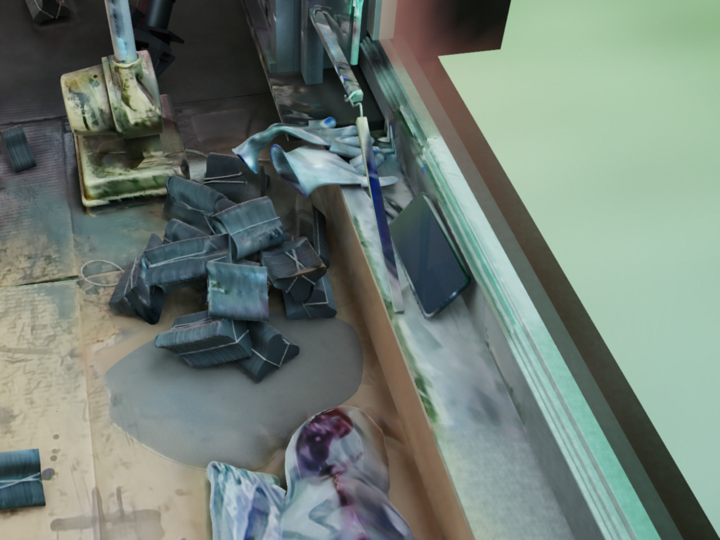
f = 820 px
How far apart are the spot at pixel 230,386 and the phone at 446,269 in real space, point to point?
(1) 34.1 centimeters (2) 50.3 centimeters

1

Depth of the spot at pixel 232,35 from the viewer?
(1) 167.1 centimeters (2) 78.9 centimeters

1

If you measured from the camera, would the phone at 446,269 or the spot at pixel 93,37 be closer?
(1) the spot at pixel 93,37 (2) the phone at 446,269

2

Could you estimate how far the stained yellow-green machine at 109,122 is from the camera?
(1) 123.6 centimeters (2) 243.2 centimeters (3) 32.0 centimeters (4) 62.9 centimeters

1

Say how far the work glove at 307,166 is from the stained yellow-green machine at 109,122.
(1) 33.3 centimeters (2) 56.3 centimeters (3) 11.6 centimeters (4) 19.7 centimeters

1

Estimate the camera's range to the spot at pixel 161,245.
(1) 41.8 centimeters (2) 199.9 centimeters (3) 118.6 centimeters (4) 70.4 centimeters

3

